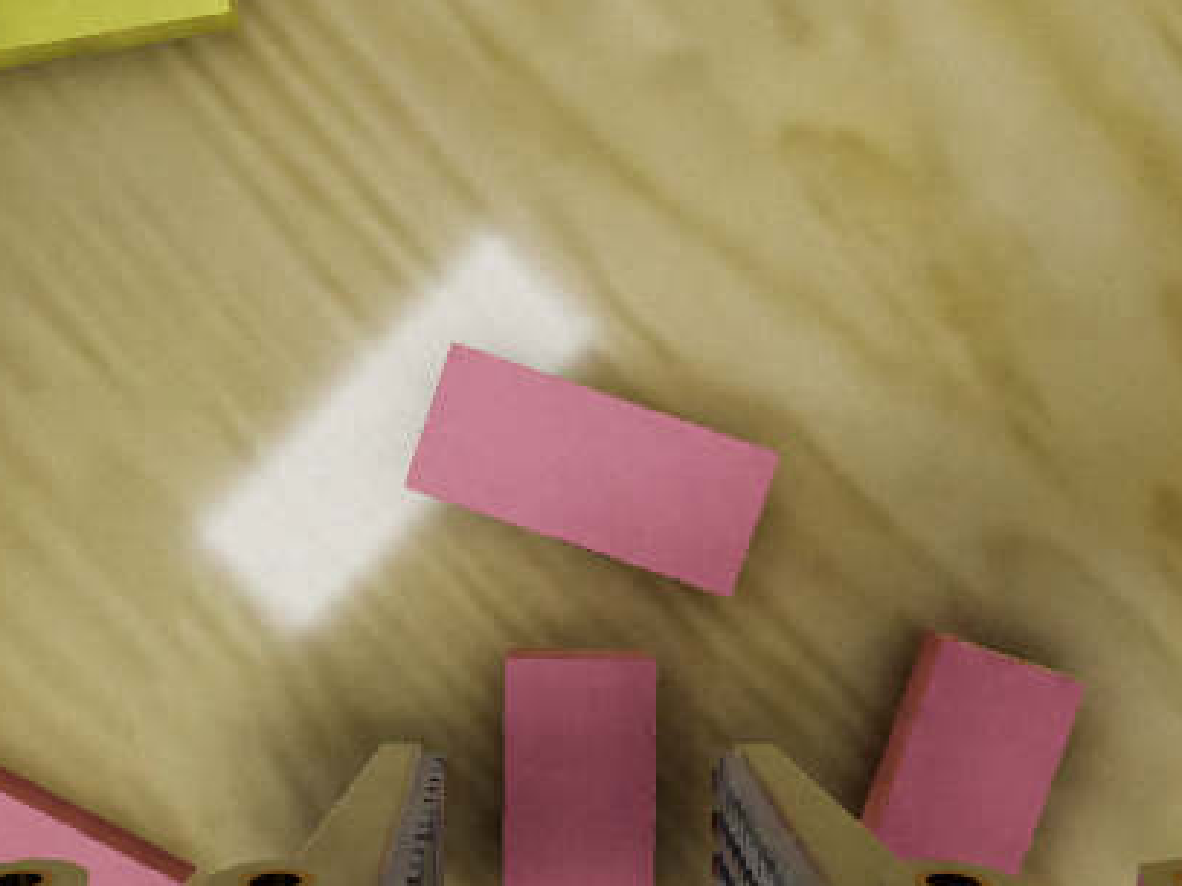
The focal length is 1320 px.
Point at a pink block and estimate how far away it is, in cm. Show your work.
Position in the image: (602, 867)
Opposite edges: (505, 820), (655, 820)
Span in pixels = 655 − 505 = 150 px
Physical span ≈ 2.0 cm
Depth = focal length × physical span ÷ span in pixels = 1320 × 2.0 ÷ 150 = 17.6 cm
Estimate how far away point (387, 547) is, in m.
0.180
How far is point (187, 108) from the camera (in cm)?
17.7
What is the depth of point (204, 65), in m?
0.176
